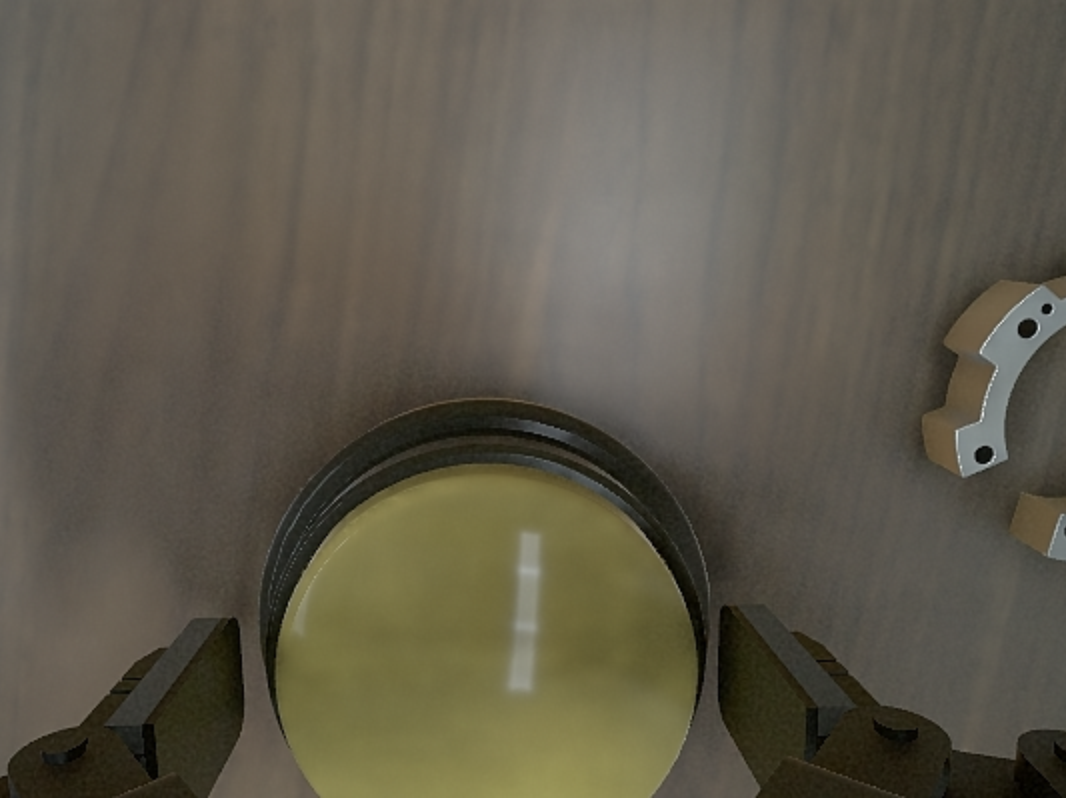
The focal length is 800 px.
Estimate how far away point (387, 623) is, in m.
0.13
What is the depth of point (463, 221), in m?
0.15
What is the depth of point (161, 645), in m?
0.17
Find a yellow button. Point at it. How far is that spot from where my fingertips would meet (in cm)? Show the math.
Where the fingertips would meet: pixel (480, 645), depth ≈ 14.8 cm
Yellow button: pixel (537, 547), depth ≈ 12.6 cm
Ahead = object depth − fingertip depth = 12.6 − 14.8 = -2.2 cm
Right of the fingertips ≈ 0.9 cm
Down from the fingertips ≈ -2.3 cm
Straight-line distance = √(ahead² + right² + down²) = √((-2.2)² + 0.9² + (-2.3)²) = 3.3 cm
